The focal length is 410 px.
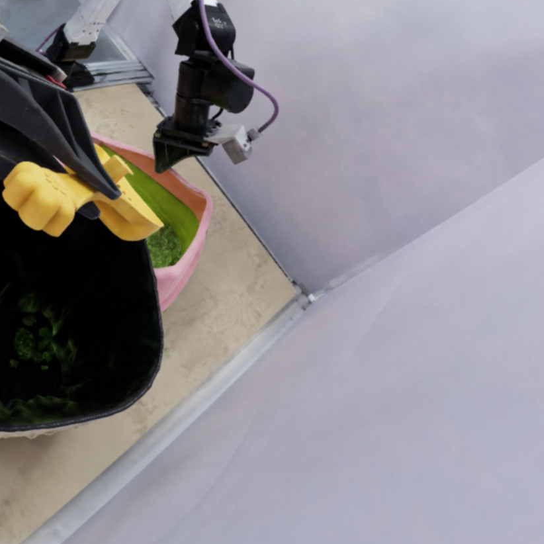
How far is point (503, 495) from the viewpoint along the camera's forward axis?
0.447 ft

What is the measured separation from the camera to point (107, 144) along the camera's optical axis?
2.285ft

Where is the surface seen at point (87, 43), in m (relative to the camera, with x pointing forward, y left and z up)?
(0.695, 0.376, 0.482)

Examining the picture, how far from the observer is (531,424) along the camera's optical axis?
0.532ft

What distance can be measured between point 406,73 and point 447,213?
0.289m

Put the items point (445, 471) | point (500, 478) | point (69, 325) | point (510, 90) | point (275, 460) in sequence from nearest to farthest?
point (500, 478)
point (445, 471)
point (275, 460)
point (69, 325)
point (510, 90)

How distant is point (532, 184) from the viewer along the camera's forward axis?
0.531 metres

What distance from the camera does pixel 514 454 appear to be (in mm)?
153

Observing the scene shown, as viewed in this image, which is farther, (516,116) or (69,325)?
(516,116)

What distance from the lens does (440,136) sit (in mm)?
713

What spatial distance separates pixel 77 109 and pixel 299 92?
68.8 centimetres

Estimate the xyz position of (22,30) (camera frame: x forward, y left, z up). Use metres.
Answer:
(0.786, 0.633, 0.636)

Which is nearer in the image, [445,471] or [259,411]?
[445,471]

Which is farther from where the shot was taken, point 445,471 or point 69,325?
point 69,325

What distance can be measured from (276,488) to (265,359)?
49.4cm

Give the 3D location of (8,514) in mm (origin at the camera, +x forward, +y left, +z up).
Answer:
(399, 355, -326)

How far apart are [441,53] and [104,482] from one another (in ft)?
3.056

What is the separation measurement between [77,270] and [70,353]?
0.112 meters

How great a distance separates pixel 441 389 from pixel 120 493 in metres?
0.495

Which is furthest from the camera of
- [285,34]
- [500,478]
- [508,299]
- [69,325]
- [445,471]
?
[285,34]

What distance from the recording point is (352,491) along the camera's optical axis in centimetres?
21.6

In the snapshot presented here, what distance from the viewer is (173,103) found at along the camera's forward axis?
1.014 metres

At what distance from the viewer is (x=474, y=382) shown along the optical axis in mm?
233
